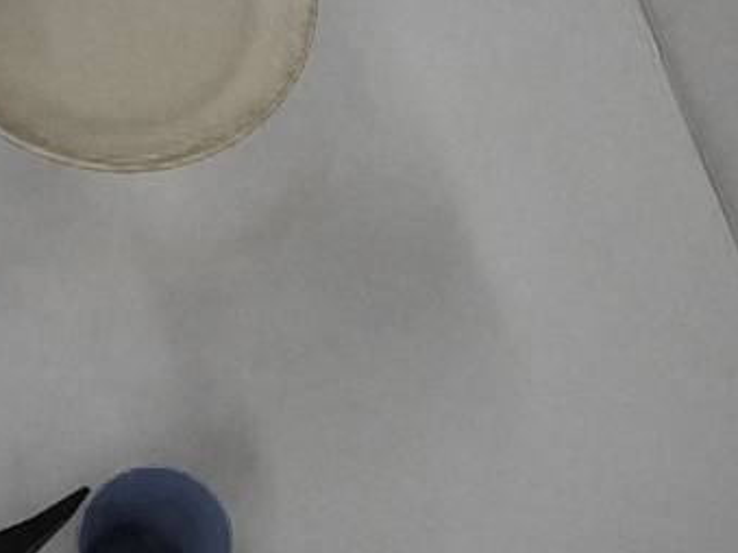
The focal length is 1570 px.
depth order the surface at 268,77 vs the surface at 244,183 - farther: the surface at 244,183
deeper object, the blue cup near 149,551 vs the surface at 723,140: the surface at 723,140
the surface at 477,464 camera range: 93.6 centimeters
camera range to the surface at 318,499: 90.3 centimeters
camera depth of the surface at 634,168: 103.6 centimeters
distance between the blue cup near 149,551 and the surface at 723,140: 45.8 centimeters
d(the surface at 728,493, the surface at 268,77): 42.6 centimeters
